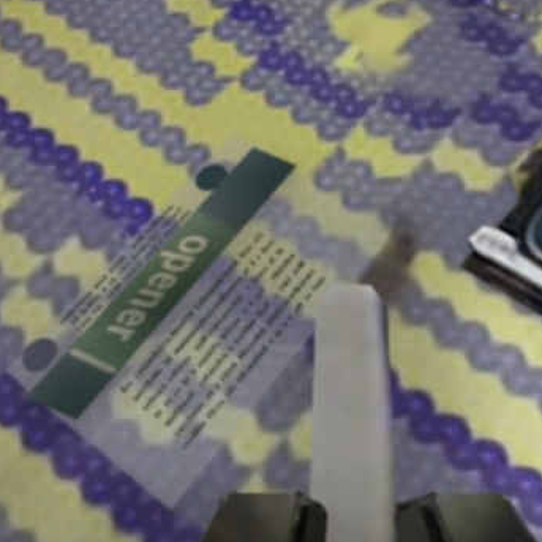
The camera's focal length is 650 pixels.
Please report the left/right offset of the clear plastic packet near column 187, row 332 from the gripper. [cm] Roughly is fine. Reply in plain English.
Compared with the fingertips, the clear plastic packet near column 187, row 332 sits off to the side by 4 centimeters to the left.
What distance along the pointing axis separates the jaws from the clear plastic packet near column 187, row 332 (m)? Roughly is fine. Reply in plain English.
Projected onto the approach axis, the distance from the fingertips to the clear plastic packet near column 187, row 332 comes to 0.07 meters.
